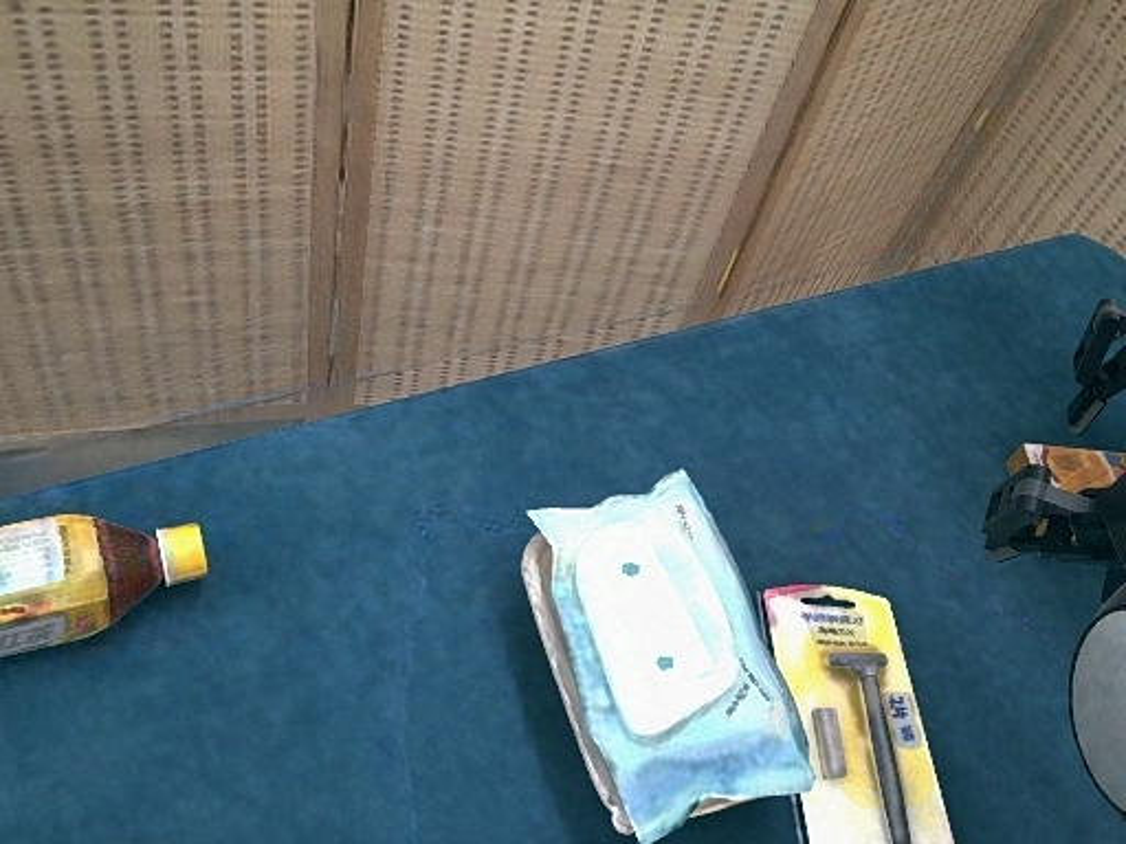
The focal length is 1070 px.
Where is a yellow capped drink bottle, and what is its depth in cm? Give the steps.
Pixel: (53, 605)
Edges: (62, 514), (87, 637)
Size in pixels = √((87 - 62)² + (637 - 514)²) = 126 px
Actual size ≈ 7.0 cm
Distance = focal length · actual size / size in pixels = 1070 · 7.0 / 126 = 59.4 cm
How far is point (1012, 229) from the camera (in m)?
1.529
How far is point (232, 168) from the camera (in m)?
1.191
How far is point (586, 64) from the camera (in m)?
1.136
